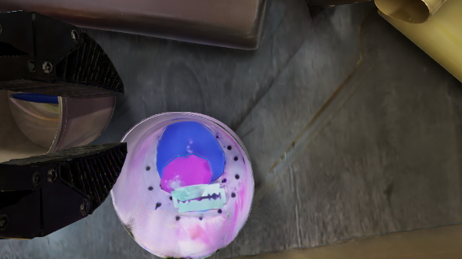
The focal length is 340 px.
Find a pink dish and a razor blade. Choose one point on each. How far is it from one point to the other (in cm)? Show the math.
Pink dish: at (141, 220), depth: about 26.1 cm
Razor blade: at (200, 195), depth: about 27.4 cm
Gap across the image: about 4.6 cm
Depth gap = 27.4 - 26.1 = 1.3 cm
Straight-line distance = sqrt(gap across the image^2 + depth gap^2) = sqrt(4.6^2 + 1.3^2) = 4.8 cm
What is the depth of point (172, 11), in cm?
22.8
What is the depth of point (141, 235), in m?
0.253
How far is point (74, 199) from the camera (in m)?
0.137
